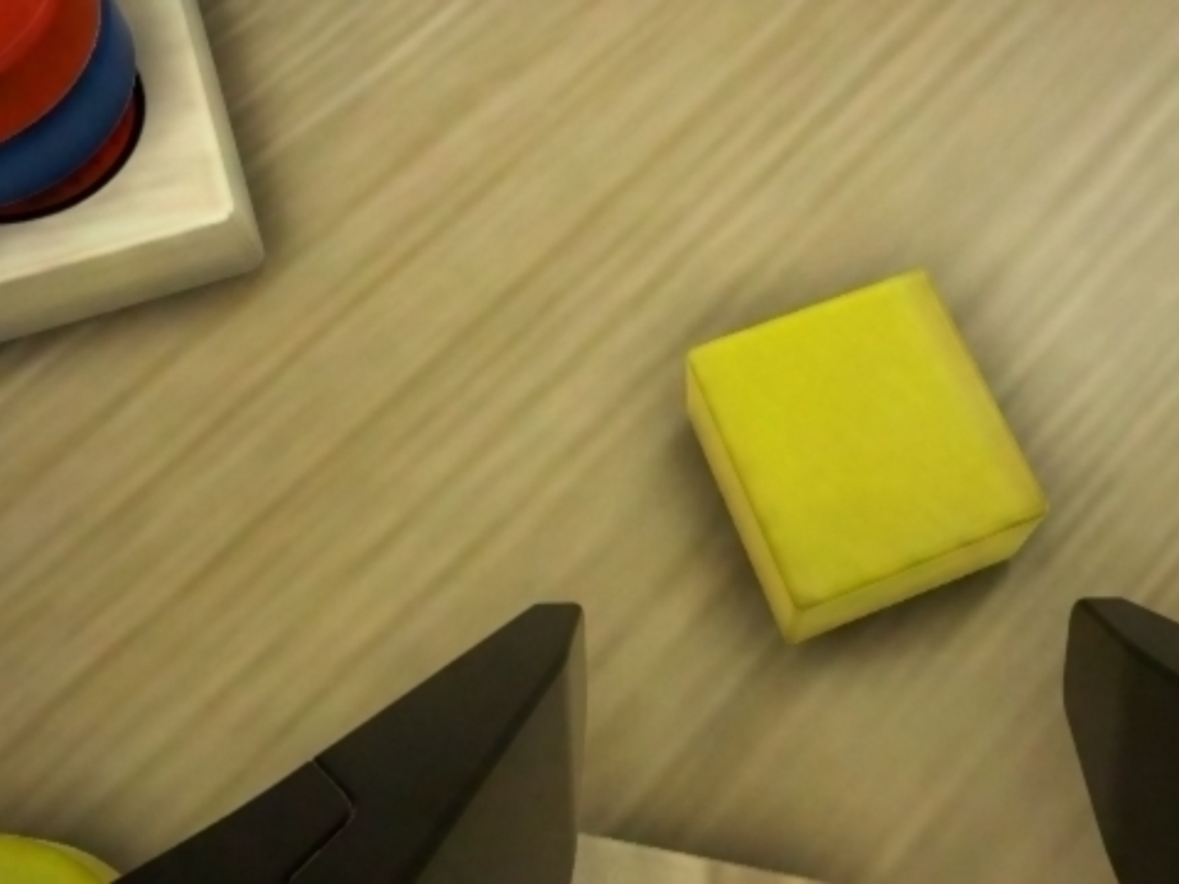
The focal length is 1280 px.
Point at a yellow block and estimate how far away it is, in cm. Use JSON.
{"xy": [843, 416], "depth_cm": 13.9}
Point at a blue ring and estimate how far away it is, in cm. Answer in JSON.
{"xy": [92, 104], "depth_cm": 14.7}
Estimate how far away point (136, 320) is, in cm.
15.9
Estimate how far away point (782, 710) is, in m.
0.14
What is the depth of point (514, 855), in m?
0.08
